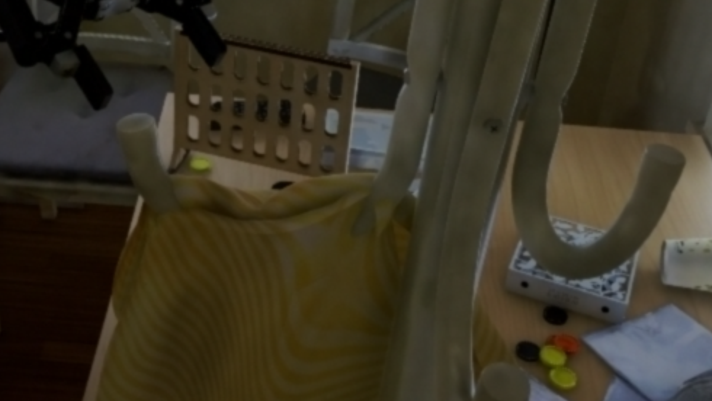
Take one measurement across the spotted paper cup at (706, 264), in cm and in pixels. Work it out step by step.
Physical size ≈ 6.9 cm
Opposite edges: (706, 238), (706, 290)
Apparent size = 290 - 238 = 52 px
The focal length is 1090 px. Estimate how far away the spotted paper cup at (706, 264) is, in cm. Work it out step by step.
Distance from the camera = focal length × physical size / apparent size = 1090 × 6.9 / 52 = 144.6 cm
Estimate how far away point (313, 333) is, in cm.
54.4
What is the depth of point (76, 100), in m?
2.242
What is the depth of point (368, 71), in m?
2.443
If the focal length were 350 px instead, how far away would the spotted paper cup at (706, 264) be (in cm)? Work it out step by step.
Distance from the camera = focal length × physical size / apparent size = 350 × 6.9 / 52 = 46.4 cm
